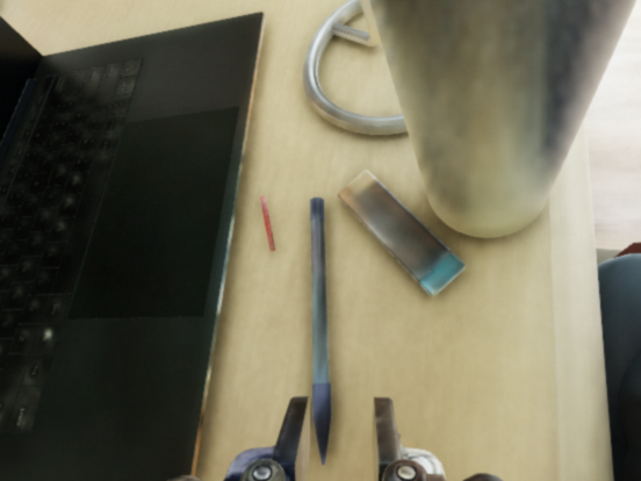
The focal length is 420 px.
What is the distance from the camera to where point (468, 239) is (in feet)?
0.763

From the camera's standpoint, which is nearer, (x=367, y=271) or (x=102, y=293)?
(x=367, y=271)

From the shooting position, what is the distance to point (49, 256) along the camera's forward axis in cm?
31.3

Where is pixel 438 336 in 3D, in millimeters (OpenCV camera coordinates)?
(64, 51, 221)

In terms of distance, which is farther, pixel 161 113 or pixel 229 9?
pixel 229 9

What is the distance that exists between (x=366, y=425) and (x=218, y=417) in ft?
0.280

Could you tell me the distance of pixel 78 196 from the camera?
32.6 centimetres

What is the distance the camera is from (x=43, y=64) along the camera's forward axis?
1.328ft

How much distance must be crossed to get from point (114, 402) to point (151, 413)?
26mm

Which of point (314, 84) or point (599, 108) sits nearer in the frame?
point (314, 84)

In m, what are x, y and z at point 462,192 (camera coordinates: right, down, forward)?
(0.064, -0.022, 0.179)

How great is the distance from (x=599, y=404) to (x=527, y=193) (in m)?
0.108

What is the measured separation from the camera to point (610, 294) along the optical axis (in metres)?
0.258

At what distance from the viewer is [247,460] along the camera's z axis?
12.8 centimetres

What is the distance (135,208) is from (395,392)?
0.701 ft

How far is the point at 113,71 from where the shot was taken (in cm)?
36.7

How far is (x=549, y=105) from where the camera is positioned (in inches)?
4.58

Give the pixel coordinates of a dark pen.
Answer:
[318, 255]
